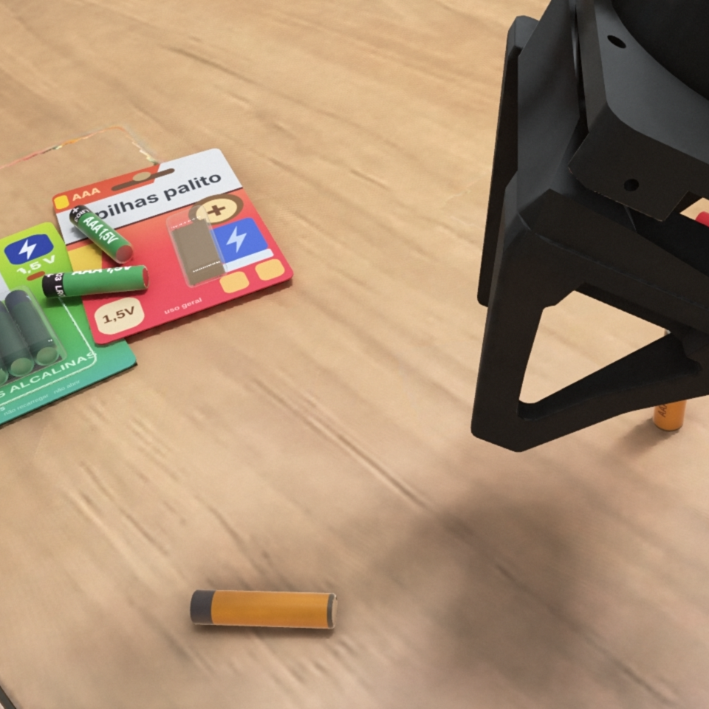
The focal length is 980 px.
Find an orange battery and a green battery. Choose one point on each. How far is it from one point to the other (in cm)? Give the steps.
Orange battery: at (317, 615), depth ~ 29.0 cm
Green battery: at (97, 280), depth ~ 41.4 cm
Offset across the image ~ 14.7 cm
Depth offset = 41.4 - 29.0 = 12.4 cm
Total distance = sqrt(offset across the image**2 + depth offset**2) = sqrt(14.7**2 + 12.4**2) = 19.2 cm
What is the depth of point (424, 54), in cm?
55.8
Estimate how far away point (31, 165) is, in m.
0.515
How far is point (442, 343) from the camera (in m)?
0.382
